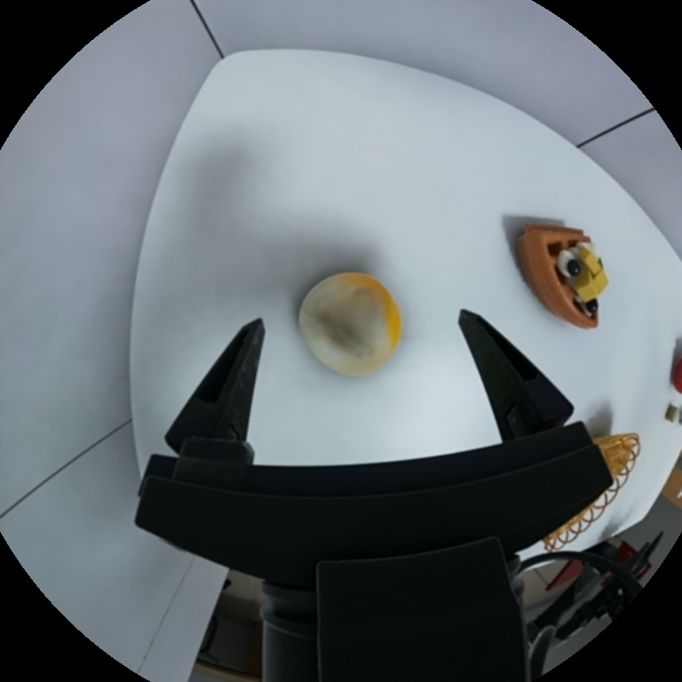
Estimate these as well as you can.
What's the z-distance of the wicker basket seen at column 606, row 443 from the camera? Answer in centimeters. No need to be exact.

19

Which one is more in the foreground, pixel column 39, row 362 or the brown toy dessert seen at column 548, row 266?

pixel column 39, row 362

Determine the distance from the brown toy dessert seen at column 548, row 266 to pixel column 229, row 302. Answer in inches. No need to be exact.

10

